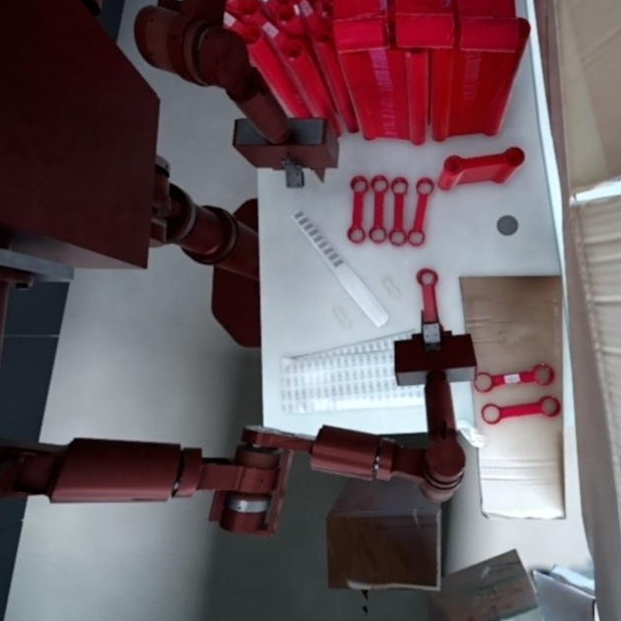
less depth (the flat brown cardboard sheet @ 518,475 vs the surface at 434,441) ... the surface at 434,441
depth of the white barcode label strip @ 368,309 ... 31 in
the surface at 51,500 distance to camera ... 20 in
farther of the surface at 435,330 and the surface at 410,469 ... the surface at 435,330
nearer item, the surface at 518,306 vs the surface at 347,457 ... the surface at 347,457
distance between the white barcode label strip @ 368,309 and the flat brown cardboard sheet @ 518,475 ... 17 in
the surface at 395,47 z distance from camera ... 21 in
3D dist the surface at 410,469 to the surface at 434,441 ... 2 in
